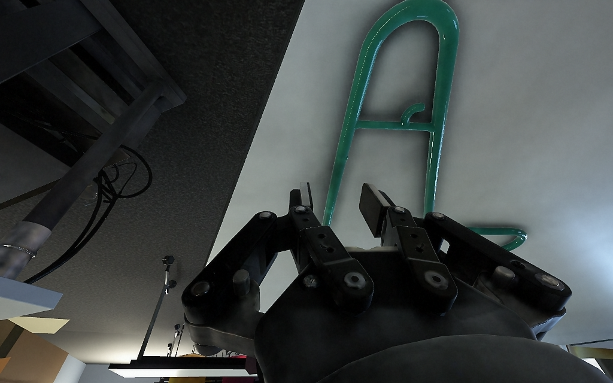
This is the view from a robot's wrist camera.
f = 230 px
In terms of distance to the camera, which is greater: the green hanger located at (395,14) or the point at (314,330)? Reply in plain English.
The green hanger located at (395,14) sits farther back.
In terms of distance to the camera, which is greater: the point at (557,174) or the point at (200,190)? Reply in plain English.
The point at (200,190) sits farther back.
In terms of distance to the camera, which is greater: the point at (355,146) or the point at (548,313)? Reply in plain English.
The point at (355,146) sits farther back.
